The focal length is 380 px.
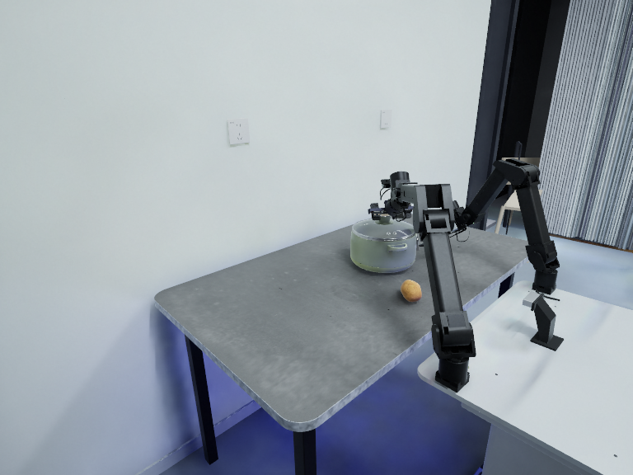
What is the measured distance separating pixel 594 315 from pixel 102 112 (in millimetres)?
1504

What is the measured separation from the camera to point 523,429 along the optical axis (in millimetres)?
722

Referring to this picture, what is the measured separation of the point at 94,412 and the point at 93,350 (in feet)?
0.74

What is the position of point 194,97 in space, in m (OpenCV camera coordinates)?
(-0.390, -0.448, 1.208)

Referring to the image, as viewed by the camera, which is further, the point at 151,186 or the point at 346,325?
the point at 151,186

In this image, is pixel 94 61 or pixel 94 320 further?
pixel 94 320

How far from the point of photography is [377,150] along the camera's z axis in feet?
6.27

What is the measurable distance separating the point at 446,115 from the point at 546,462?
191.8 cm

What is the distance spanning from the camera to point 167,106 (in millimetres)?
1158

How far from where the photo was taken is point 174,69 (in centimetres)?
114.4

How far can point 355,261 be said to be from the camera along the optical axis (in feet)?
4.58

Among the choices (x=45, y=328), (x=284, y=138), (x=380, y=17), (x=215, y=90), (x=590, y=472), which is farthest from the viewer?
(x=380, y=17)

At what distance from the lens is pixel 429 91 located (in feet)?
6.88

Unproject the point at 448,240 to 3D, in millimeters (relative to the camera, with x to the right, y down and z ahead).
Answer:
(310, 7, 881)

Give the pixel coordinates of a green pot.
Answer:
(401,251)

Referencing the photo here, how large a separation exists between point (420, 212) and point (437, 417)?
1.21 metres

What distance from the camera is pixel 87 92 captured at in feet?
3.31

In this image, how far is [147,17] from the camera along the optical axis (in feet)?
3.48
